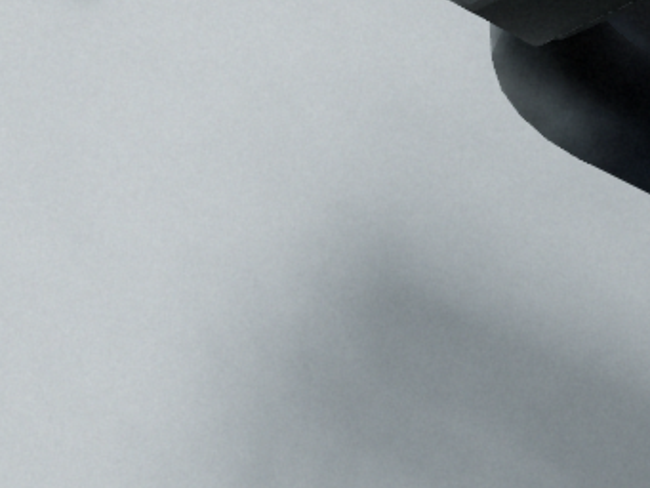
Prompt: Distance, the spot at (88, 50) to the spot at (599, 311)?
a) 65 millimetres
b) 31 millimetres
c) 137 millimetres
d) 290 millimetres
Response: a

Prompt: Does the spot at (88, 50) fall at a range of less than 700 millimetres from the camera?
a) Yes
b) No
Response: a

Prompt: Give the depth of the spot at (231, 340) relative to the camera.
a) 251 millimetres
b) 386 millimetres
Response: a

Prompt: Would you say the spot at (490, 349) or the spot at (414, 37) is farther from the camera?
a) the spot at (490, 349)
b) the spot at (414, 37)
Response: b

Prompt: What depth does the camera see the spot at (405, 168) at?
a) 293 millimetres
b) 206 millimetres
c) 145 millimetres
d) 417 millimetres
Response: a

